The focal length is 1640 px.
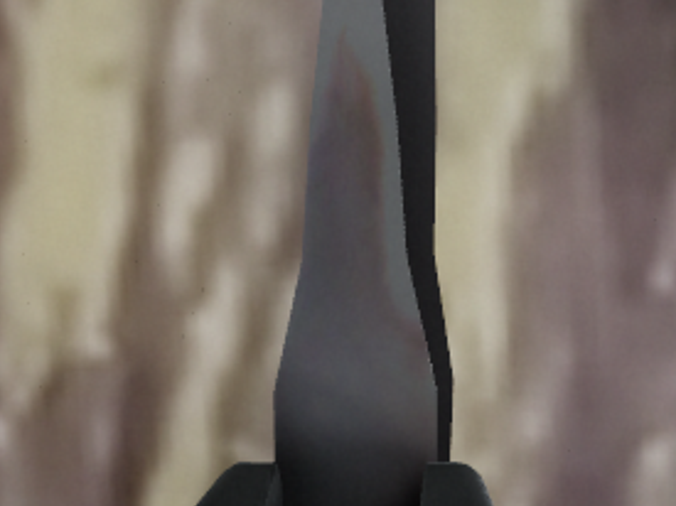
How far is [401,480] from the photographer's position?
10.6 cm

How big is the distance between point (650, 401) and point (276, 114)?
41mm

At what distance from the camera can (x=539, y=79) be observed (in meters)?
0.142

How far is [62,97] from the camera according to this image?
0.147m

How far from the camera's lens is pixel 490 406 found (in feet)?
0.475

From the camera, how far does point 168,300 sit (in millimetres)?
147

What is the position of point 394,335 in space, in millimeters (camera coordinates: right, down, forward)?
(4, 5, 105)

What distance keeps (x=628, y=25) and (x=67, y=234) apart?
0.052m

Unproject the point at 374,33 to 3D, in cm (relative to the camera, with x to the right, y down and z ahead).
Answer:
(0.2, -1.4, 10.3)

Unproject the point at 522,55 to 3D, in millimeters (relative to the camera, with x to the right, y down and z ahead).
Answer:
(16, -17, 142)

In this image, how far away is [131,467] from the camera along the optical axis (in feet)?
0.488

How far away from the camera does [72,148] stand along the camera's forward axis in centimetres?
14.7

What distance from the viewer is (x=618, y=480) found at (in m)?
0.144

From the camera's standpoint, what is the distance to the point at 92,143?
0.147m

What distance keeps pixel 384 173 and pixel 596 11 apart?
0.147 ft

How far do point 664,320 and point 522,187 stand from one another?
17 millimetres
